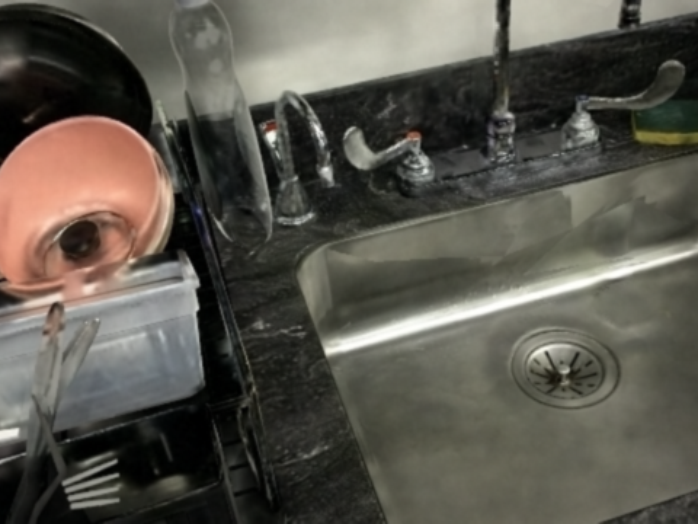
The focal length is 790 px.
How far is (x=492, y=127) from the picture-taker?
86.6 centimetres

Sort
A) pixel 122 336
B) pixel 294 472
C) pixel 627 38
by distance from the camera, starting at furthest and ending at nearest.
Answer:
pixel 627 38 > pixel 294 472 > pixel 122 336

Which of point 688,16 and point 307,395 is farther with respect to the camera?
point 688,16

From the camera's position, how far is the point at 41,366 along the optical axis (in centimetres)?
36.9

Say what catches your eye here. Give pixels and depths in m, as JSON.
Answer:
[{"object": "green yellow sponge", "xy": [663, 122], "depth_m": 0.910}, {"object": "clear plastic bottle", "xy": [233, 175], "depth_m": 0.764}, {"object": "sink basket strainer", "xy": [566, 370], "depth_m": 0.856}, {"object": "pink bowl", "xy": [22, 223], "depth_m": 0.626}, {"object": "small faucet", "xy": [294, 216], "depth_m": 0.849}, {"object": "grey utensil", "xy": [45, 358], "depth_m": 0.368}]

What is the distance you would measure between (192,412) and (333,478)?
18.1cm

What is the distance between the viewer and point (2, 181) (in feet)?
2.009

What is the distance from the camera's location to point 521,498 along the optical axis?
73.2 cm

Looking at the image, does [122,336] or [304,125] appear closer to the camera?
[122,336]

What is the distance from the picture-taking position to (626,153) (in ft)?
2.965

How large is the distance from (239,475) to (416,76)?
1.623 ft

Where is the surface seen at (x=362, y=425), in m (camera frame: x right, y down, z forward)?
(0.014, 0.168, 0.814)

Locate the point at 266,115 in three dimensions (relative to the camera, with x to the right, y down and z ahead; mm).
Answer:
(-89, -158, 861)

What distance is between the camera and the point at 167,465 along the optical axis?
0.466m

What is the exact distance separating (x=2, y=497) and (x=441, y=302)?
0.561 m

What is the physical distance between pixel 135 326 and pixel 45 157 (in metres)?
0.248

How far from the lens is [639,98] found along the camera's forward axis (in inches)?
33.99

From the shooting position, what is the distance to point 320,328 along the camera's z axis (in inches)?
34.44
